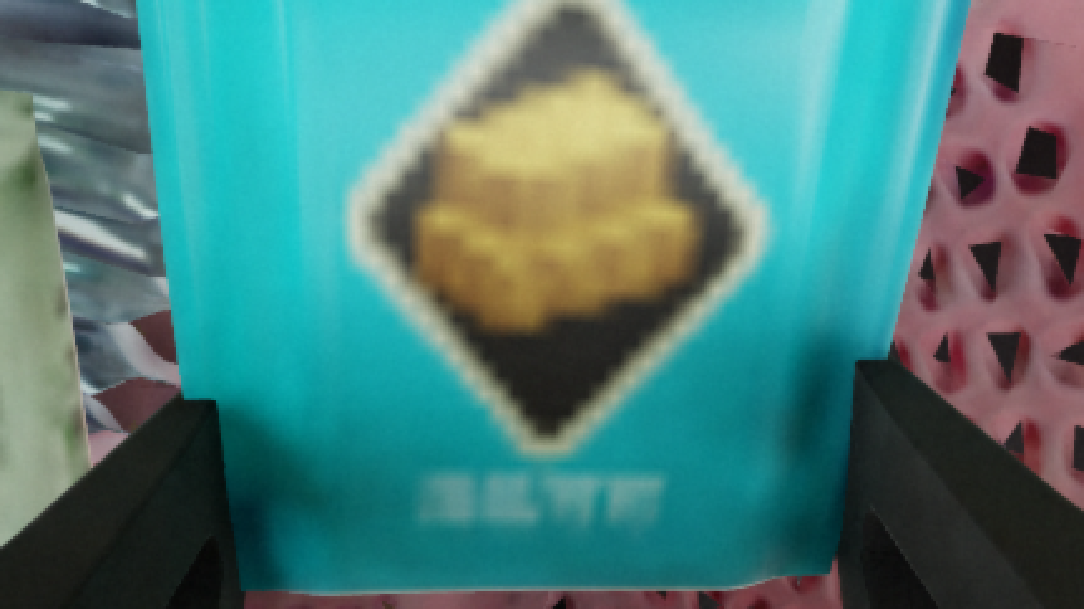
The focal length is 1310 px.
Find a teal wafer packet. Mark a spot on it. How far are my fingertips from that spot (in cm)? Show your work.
Where the fingertips would meet: at (537, 409), depth ≈ 11.9 cm
Teal wafer packet: at (441, 240), depth ≈ 9.9 cm
Ahead = object depth - fingertip depth = 9.9 - 11.9 = -2.0 cm
Right of the fingertips ≈ -0.7 cm
Down from the fingertips ≈ -1.5 cm
Total distance = √(ahead² + right² + down²) = √((-2.0)² + (-0.7)² + (-1.5)²) = 2.6 cm
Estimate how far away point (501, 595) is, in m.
0.267
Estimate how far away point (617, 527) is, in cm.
10.8
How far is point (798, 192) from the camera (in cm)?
9.7
